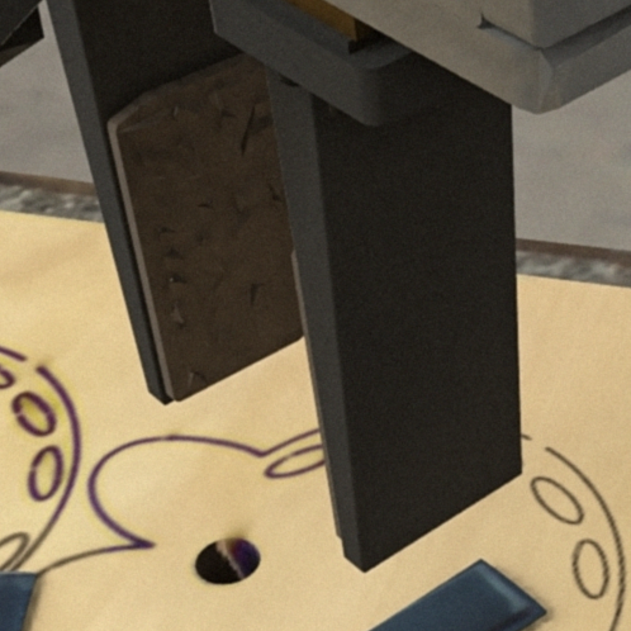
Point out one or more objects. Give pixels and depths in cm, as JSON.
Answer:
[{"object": "flat blue rectangular tile", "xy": [465, 622], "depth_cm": 31.0}]

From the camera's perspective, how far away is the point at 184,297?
27.2 cm

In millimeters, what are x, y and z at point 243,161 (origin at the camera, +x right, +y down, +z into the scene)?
(-9, -20, 268)

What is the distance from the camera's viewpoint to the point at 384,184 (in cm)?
21.9

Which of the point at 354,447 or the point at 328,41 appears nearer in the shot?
the point at 328,41

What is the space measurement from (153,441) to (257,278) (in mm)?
84

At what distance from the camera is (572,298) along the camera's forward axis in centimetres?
37.3

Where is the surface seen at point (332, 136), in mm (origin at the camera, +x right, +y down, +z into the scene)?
(2, -18, 210)

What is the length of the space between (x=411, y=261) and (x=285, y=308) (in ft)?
0.193

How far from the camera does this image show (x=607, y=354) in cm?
35.9

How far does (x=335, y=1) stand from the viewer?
17.6 centimetres

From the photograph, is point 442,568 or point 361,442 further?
point 442,568

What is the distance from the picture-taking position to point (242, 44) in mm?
200

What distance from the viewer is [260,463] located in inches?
13.70

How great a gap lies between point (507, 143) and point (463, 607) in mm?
106

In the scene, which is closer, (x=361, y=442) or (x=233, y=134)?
(x=361, y=442)

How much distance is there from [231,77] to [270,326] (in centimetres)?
3.9

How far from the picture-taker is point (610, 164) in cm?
216.5
